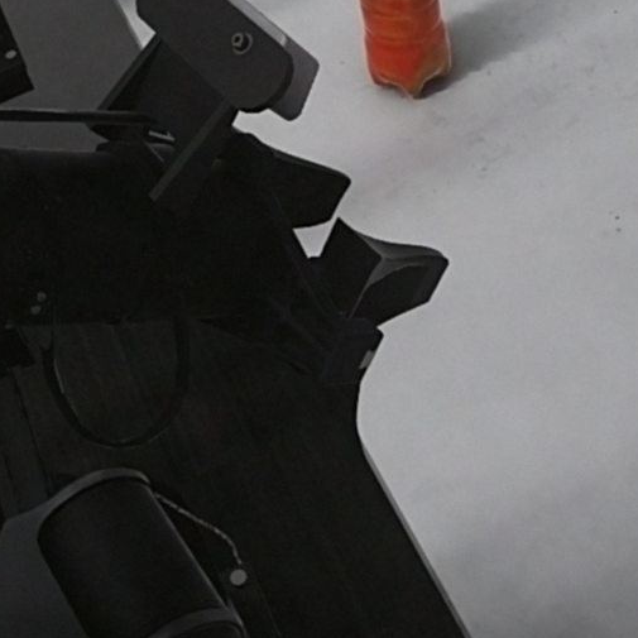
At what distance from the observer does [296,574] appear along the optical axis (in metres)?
1.579

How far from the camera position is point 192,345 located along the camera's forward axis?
5.921ft

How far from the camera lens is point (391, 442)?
31.31 inches

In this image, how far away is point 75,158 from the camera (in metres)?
0.398

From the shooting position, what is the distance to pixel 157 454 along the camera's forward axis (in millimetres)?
1710

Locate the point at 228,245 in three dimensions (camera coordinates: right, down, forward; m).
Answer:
(-0.030, -0.024, 0.427)

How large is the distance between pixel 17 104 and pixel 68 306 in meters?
1.246

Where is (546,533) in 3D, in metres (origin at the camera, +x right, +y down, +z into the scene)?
(0.126, 0.118, 0.745)

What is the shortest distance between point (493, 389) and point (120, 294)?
0.438 meters

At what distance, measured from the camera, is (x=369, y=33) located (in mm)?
931

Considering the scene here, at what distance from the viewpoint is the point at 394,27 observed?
0.908m

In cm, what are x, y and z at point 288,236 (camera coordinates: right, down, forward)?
(-1.0, -2.8, 43.3)

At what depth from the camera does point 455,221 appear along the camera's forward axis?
0.888m

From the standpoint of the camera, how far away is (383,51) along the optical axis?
93.1 cm
